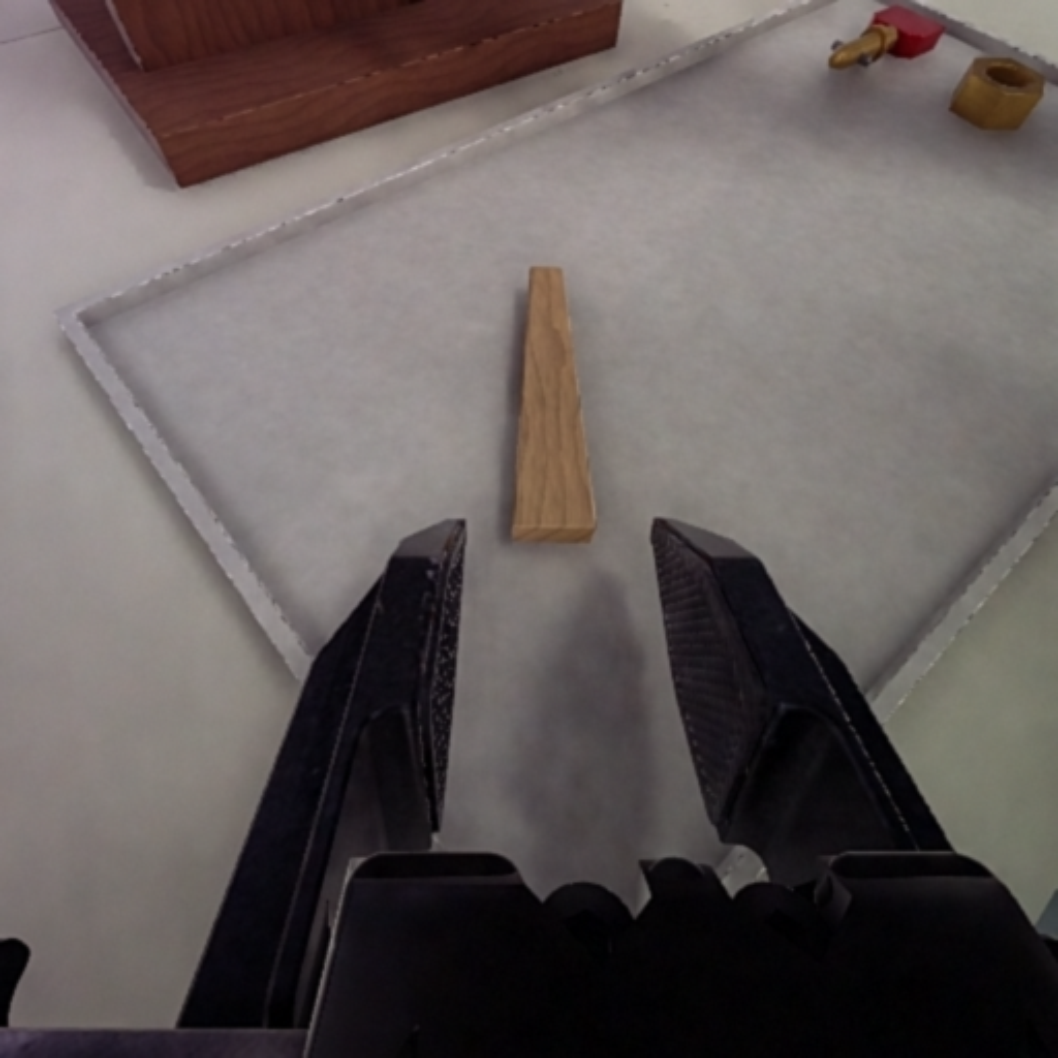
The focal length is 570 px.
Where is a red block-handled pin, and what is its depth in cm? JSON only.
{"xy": [920, 38], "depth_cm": 22.8}
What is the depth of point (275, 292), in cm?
15.7
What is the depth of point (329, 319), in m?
0.15
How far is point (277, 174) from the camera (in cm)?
18.8
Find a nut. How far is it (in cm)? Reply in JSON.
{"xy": [984, 102], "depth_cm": 20.9}
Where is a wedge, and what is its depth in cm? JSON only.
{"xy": [556, 480], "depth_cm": 12.4}
